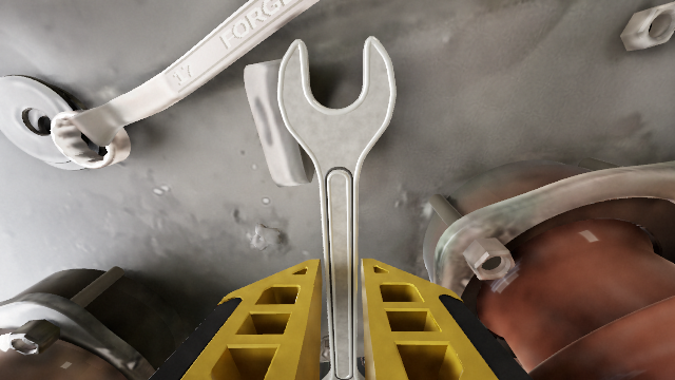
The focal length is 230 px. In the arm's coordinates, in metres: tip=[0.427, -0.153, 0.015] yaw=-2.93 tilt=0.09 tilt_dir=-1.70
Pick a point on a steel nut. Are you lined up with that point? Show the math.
Steel nut: at (656, 16)
Where the gripper would land: (339, 206)
Offset right in the picture ≈ 0.137 m
Offset up in the picture ≈ 0.092 m
Picture right, in the arm's axes = (cos(yaw), sin(yaw)) = (cos(-2.93), sin(-2.93)) = (-0.978, -0.210)
Picture up, in the arm's axes = (-sin(yaw), cos(yaw)) = (0.210, -0.978)
Move = offset right · picture right + offset up · picture up = 0.137 · (-0.978, -0.210) + 0.092 · (0.210, -0.978) = (-0.115, -0.119) m
Target = tip + move = (0.427, -0.153) + (-0.115, -0.119) = (0.312, -0.272) m
Length of the move = √((-0.115)² + (-0.119)²) = 0.165 m
Lined up (within 0.02 m)? 0.165 ≥ 0.02, so no
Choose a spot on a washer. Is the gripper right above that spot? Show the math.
Washer: at (33, 118)
Where the gripper would land: (339, 206)
Offset right in the picture ≈ -0.156 m
Offset up in the picture ≈ 0.058 m
Picture right, in the arm's axes = (cos(yaw), sin(yaw)) = (cos(-2.93), sin(-2.93)) = (-0.978, -0.210)
Picture up, in the arm's axes = (-sin(yaw), cos(yaw)) = (0.210, -0.978)
Move = offset right · picture right + offset up · picture up = -0.156 · (-0.978, -0.210) + 0.058 · (0.210, -0.978) = (0.165, -0.024) m
Target = tip + move = (0.427, -0.153) + (0.165, -0.024) = (0.592, -0.177) m
Length of the move = √(0.165² + (-0.024)²) = 0.167 m
Lined up (within 0.02 m)? 0.167 ≥ 0.02, so no
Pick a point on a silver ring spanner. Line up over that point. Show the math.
Silver ring spanner: at (72, 146)
Where the gripper would land: (339, 206)
Offset right in the picture ≈ -0.133 m
Offset up in the picture ≈ 0.045 m
Picture right, in the arm's axes = (cos(yaw), sin(yaw)) = (cos(-2.93), sin(-2.93)) = (-0.978, -0.210)
Picture up, in the arm's axes = (-sin(yaw), cos(yaw)) = (0.210, -0.978)
Move = offset right · picture right + offset up · picture up = -0.133 · (-0.978, -0.210) + 0.045 · (0.210, -0.978) = (0.140, -0.016) m
Target = tip + move = (0.427, -0.153) + (0.140, -0.016) = (0.567, -0.169) m
Length of the move = √(0.140² + (-0.016)²) = 0.141 m
Lined up before the move (within 0.02 m)? 0.141 ≥ 0.02, so no
